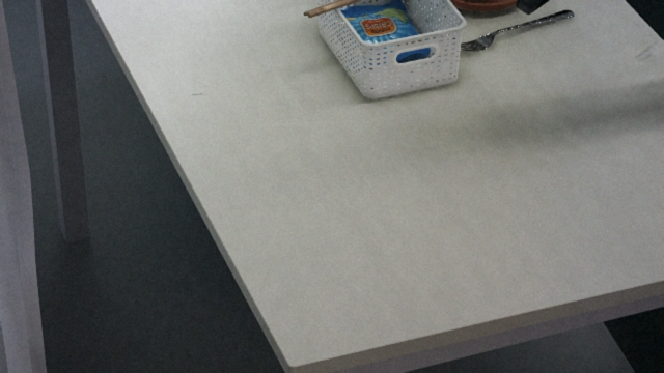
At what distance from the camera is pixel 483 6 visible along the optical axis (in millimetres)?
2984

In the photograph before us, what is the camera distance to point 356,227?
8.522ft

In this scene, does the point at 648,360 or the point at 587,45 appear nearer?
the point at 587,45

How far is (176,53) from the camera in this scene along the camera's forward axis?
2.931 metres

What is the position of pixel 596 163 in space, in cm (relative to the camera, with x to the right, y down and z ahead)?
(32.8, -2.9, 270.1)

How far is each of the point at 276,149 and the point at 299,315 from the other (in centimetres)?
33.9

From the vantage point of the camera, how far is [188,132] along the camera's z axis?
2.773 m

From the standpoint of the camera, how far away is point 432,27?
292.7 centimetres

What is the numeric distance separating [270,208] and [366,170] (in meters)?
0.142

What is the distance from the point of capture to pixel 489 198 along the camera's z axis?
8.669ft

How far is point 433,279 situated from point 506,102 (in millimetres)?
392

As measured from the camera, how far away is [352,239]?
8.454ft

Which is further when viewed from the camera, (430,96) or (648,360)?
(648,360)

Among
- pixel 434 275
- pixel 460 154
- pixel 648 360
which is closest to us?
pixel 434 275

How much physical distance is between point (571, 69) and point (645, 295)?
46.9 cm

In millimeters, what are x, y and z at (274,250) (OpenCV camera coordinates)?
(-68, 75, 2562)

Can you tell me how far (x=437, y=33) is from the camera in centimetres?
278.9
